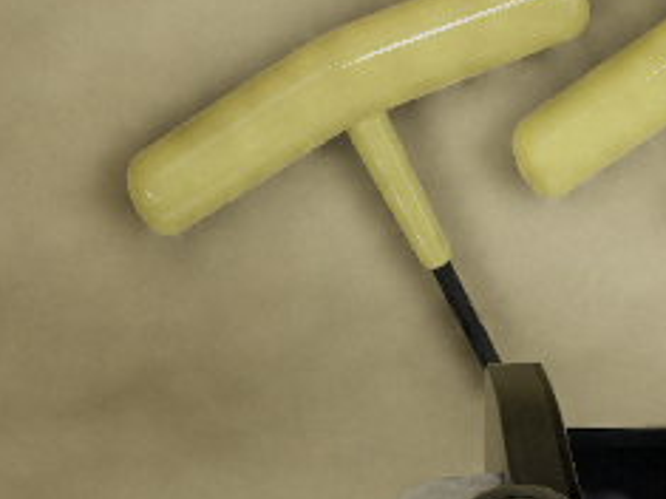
What is the true 3D distance from point <449, 401> to point <194, 330>? Round it. Reply in plain English.
The segment joining point <449, 401> and point <194, 330> has a length of 2in.
please estimate depth for the yellow hex key at <403, 35>
Round it. Reply in plain English.
Looking through the camera, the yellow hex key at <403, 35> is about 8in away.
depth of point <613, 148>
Round it. Reply in plain English.
Seen from the camera, point <613, 148> lies at a depth of 9in.
How far is point <131, 97> from point <613, 148>? Round it. Reply in plain English.
The distance from point <131, 97> to point <613, 148> is 3in.
Looking at this photo, what's the depth of point <148, 378>? Round it. Reply in plain English.
The camera sees point <148, 378> at a depth of 10in.
How far away from the viewer does point <449, 401> sit? Round it. Reply in plain English.
From the look of it, point <449, 401> is 10in from the camera.
how far away is point <474, 199> from the camera in this shot
Round it. Reply in plain English.
The range from the camera to point <474, 199> is 9in.
